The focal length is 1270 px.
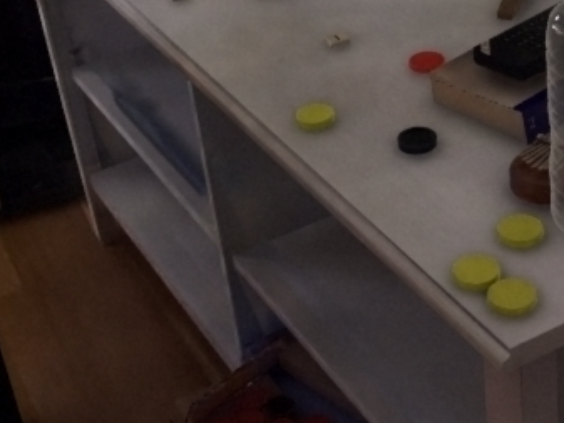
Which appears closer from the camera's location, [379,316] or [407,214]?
[407,214]

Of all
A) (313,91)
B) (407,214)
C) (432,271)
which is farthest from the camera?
(313,91)

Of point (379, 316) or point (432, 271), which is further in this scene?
point (379, 316)

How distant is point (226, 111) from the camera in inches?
44.80

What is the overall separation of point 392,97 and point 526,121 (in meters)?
0.14

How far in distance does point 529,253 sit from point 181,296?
0.87 metres

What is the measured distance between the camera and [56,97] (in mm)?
2269

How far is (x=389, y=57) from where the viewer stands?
3.786 feet

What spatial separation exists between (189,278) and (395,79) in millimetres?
687

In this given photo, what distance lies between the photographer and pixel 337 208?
983mm

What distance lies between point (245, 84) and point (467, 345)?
35.6 cm

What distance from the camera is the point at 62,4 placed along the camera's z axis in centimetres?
182.9

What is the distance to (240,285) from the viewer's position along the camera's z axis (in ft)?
4.85

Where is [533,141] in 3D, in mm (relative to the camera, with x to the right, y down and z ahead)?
(199, -56, 1007)

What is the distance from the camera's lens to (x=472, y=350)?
127.4 centimetres

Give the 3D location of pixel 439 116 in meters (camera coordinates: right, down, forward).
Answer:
(0.131, -0.079, 1.059)

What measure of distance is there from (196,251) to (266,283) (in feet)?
1.29

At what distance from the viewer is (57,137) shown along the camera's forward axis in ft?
7.59

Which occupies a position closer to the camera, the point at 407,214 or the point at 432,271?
the point at 432,271

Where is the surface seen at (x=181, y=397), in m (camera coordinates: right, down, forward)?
(-0.135, 0.248, 1.731)

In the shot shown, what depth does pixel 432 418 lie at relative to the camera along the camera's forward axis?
3.952 feet

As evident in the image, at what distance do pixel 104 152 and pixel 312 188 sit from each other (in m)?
1.01

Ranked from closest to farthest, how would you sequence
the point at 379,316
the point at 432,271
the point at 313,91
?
the point at 432,271, the point at 313,91, the point at 379,316
